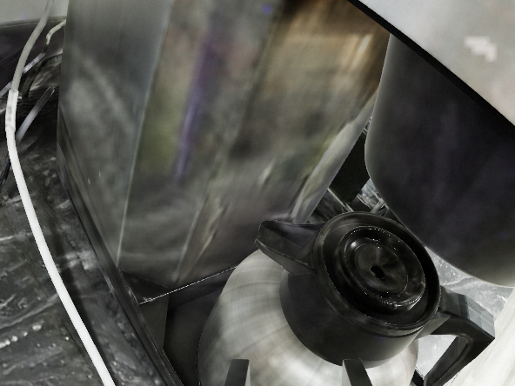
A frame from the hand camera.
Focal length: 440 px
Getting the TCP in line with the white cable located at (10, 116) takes 27 cm left and 14 cm up.
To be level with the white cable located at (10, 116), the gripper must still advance 21 cm.
